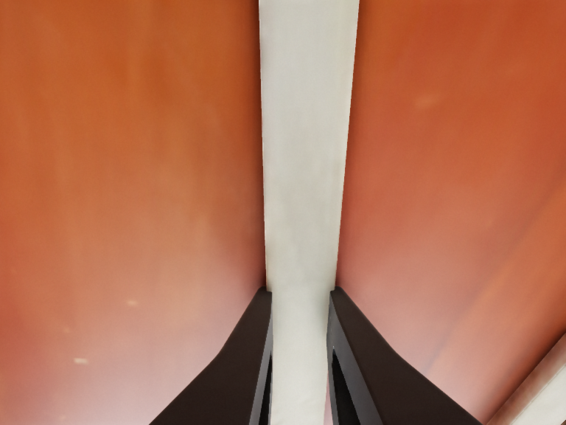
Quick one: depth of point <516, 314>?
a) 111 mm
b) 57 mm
a) 111 mm

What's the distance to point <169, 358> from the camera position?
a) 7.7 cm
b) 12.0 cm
b) 12.0 cm

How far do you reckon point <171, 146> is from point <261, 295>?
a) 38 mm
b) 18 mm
a) 38 mm

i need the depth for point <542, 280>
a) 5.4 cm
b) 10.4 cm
b) 10.4 cm

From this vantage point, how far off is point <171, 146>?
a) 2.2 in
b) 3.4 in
b) 3.4 in

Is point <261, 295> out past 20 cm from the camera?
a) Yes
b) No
b) No

